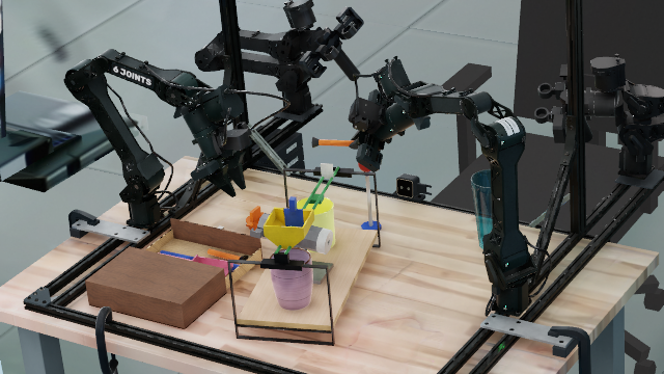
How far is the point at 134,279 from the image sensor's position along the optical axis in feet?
12.570

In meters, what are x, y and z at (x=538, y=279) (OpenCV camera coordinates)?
(0.427, 0.192, 3.812)

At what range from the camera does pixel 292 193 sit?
425.8 centimetres

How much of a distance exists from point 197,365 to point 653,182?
1.155m

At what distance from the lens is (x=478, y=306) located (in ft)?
12.298

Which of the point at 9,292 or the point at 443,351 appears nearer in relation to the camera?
the point at 443,351

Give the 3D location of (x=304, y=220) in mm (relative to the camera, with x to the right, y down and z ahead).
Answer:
(-55, 67, 3661)

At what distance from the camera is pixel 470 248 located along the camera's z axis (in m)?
3.965

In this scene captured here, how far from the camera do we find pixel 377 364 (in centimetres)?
358.7

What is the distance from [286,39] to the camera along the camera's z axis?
4472mm

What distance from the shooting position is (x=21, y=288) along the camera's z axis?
3.960 meters

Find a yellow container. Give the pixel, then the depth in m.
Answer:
(285,238), 3.607 m

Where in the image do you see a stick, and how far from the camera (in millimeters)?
[315,141], 3913 millimeters

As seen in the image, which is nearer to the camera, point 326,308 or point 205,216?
point 326,308

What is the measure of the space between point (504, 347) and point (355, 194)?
0.770m

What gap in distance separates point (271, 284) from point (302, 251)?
0.436ft

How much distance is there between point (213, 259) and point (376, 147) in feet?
1.432

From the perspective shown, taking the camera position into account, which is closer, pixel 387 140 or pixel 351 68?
pixel 387 140

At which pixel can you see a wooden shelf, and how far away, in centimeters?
(346, 257), 388.7 centimeters

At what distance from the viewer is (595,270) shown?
3843mm
